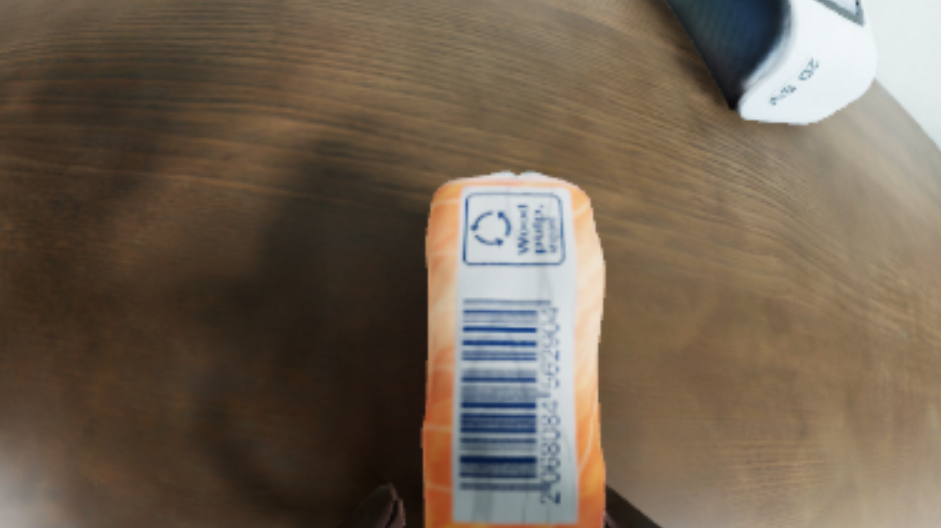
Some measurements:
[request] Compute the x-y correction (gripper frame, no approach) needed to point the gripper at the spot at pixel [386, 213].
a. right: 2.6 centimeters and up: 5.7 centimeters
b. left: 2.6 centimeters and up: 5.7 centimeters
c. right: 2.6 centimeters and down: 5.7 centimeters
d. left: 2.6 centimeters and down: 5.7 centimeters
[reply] b
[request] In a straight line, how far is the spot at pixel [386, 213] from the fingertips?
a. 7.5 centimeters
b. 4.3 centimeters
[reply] a
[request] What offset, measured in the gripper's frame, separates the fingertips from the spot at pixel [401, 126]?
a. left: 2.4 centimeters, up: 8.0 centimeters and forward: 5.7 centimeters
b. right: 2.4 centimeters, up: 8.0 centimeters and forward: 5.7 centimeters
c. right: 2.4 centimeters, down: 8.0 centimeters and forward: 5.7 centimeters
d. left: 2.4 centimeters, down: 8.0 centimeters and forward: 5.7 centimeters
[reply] a
